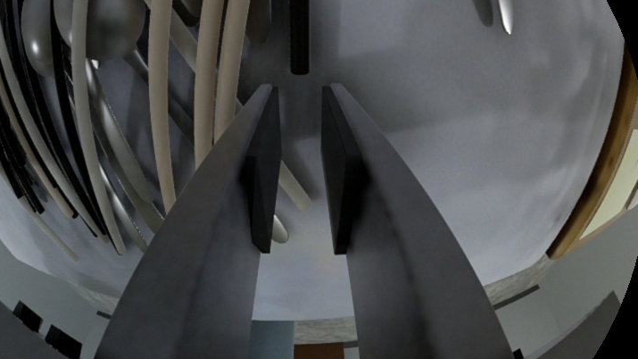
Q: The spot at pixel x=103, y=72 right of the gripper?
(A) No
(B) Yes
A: (A) No
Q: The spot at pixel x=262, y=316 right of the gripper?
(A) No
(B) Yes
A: (A) No
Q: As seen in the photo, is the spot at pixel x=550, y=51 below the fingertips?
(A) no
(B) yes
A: (A) no
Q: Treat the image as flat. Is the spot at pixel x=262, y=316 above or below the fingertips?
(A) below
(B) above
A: (A) below
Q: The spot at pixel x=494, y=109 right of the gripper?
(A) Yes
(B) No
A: (A) Yes
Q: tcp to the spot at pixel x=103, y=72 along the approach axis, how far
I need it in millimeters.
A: 8 mm
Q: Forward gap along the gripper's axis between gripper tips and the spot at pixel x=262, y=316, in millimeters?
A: 8 mm
